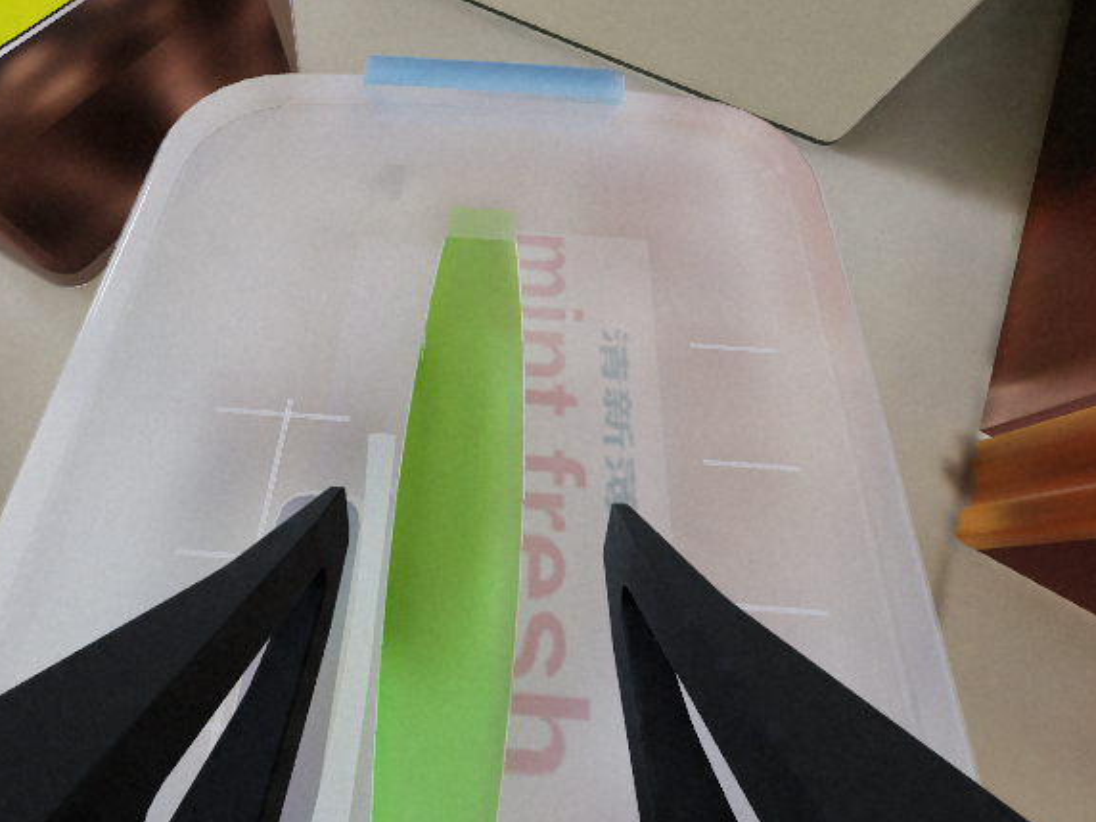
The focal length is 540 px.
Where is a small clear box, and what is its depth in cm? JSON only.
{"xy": [449, 73], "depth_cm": 17.1}
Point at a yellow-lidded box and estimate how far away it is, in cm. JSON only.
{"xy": [96, 68], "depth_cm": 25.4}
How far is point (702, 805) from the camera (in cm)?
7.7
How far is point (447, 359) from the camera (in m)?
0.131
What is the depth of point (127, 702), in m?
0.050
